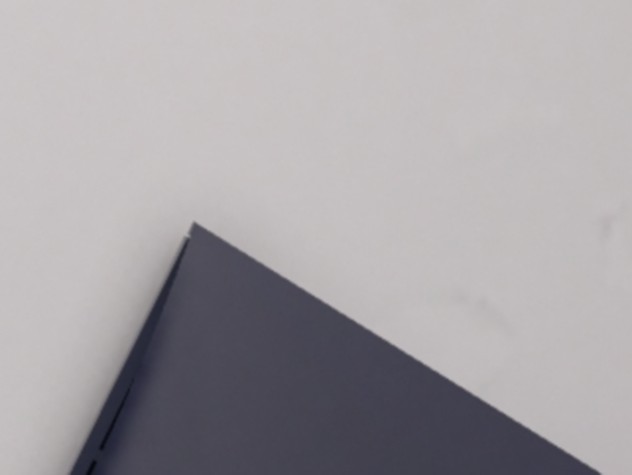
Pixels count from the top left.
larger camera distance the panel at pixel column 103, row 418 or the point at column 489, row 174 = The point at column 489, row 174
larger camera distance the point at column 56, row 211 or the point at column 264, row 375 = The point at column 56, row 211
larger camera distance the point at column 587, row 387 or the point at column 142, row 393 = The point at column 587, row 387
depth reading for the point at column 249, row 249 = 24 cm
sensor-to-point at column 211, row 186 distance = 24 cm
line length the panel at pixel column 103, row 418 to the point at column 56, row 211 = 3 cm
